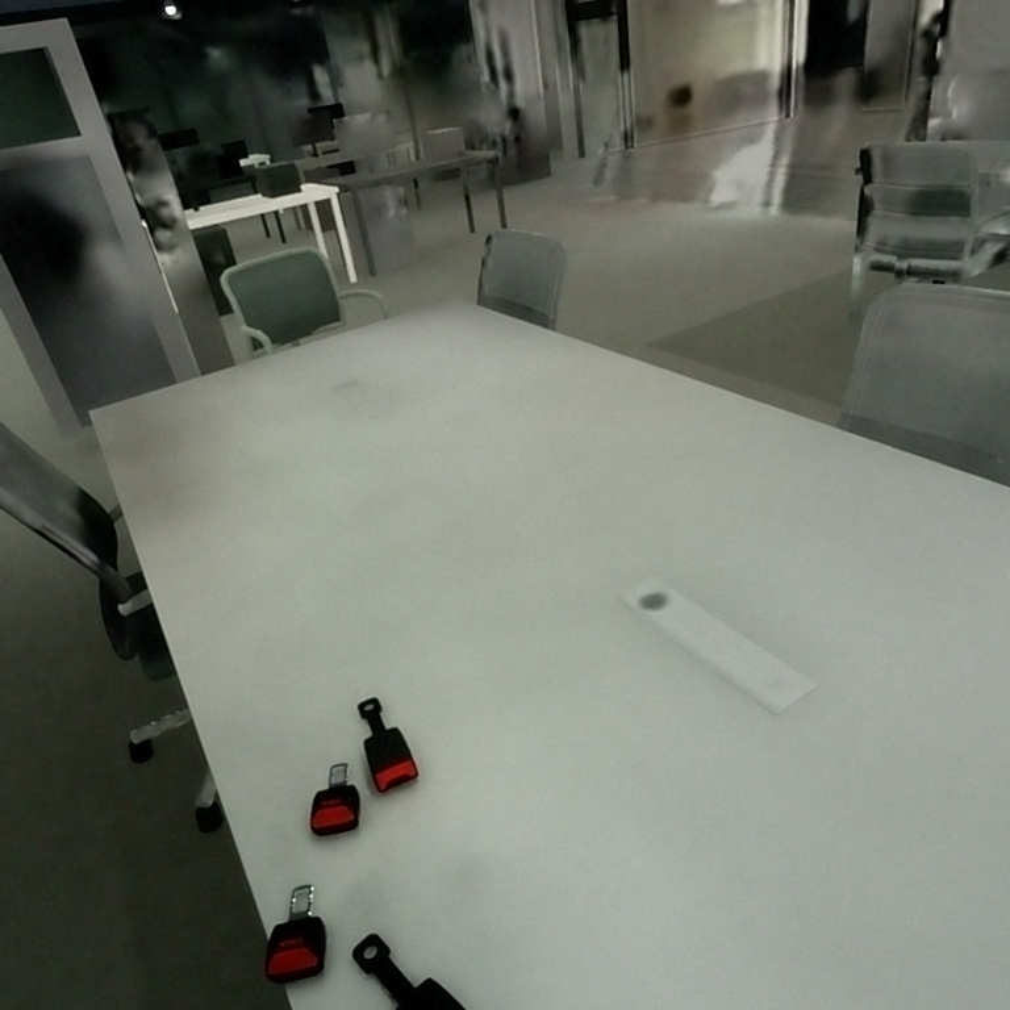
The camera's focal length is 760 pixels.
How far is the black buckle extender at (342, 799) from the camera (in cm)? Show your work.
Real span ≈ 5.1 cm
Endpoints: (312, 799), (360, 799)
Span in the image = 360 − 312 = 48 px
Depth = focal length × real span ÷ span in the image = 760 × 5.1 ÷ 48 = 80.7 cm
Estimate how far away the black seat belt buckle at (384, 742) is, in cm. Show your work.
Real span ≈ 4.7 cm
Endpoints: (364, 750), (402, 735)
Span in the image = √((402 − 364)² + (750 − 735)²) = 41 px
Depth = focal length × real span ÷ span in the image = 760 × 4.7 ÷ 41 = 87.1 cm
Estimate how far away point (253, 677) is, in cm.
107.6
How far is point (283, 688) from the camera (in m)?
1.048
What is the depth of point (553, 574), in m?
1.187
